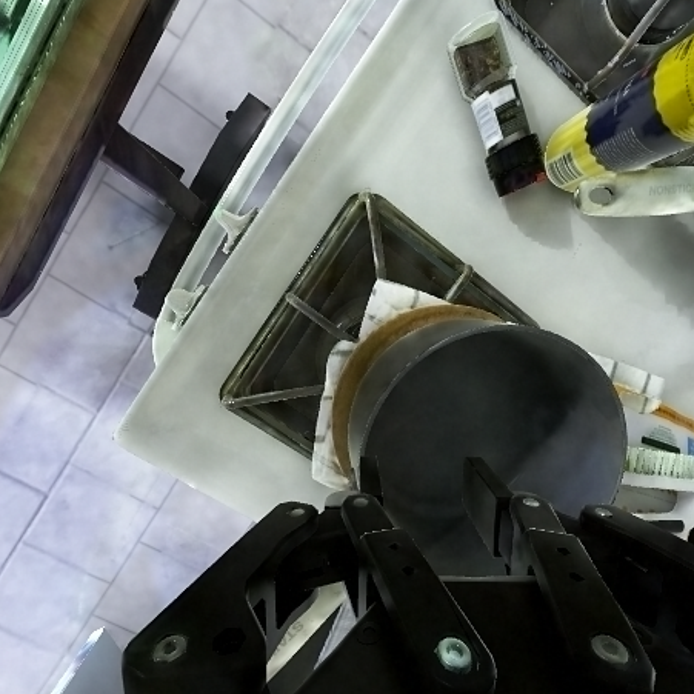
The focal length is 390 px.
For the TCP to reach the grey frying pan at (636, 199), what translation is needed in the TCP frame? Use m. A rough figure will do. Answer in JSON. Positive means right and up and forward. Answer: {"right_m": 0.14, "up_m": 0.13, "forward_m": 0.08}
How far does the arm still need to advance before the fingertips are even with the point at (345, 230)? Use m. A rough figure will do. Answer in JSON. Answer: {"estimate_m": 0.18}
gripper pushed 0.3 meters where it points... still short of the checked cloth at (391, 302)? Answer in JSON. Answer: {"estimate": false}
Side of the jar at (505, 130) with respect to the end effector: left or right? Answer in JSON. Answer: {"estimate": "right"}
